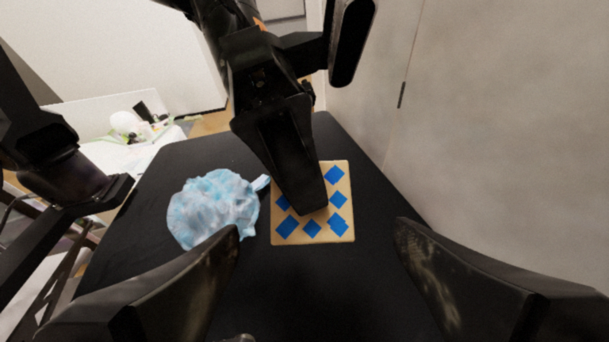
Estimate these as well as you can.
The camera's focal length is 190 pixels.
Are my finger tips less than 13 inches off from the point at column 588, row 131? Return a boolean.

true

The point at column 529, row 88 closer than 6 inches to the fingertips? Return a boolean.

false

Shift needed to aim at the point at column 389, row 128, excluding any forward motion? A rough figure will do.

right by 6 inches and up by 2 inches

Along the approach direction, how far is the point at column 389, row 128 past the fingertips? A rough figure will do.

11 inches

